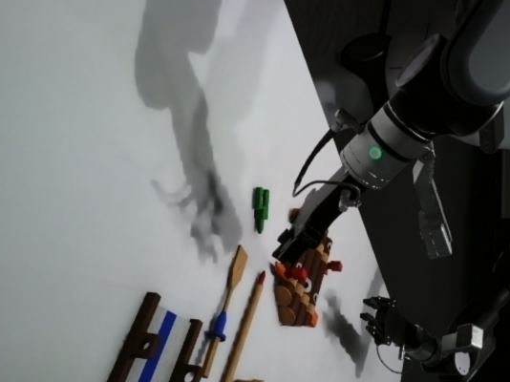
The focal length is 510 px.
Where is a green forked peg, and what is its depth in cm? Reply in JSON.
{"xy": [264, 206], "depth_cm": 72.5}
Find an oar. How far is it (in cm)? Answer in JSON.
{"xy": [218, 332], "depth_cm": 60.0}
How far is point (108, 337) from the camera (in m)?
0.470
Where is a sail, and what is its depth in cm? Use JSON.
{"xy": [150, 371], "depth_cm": 51.5}
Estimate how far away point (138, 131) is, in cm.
51.1
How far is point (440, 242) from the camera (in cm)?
54.0
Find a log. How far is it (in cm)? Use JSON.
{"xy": [283, 286], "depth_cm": 76.1}
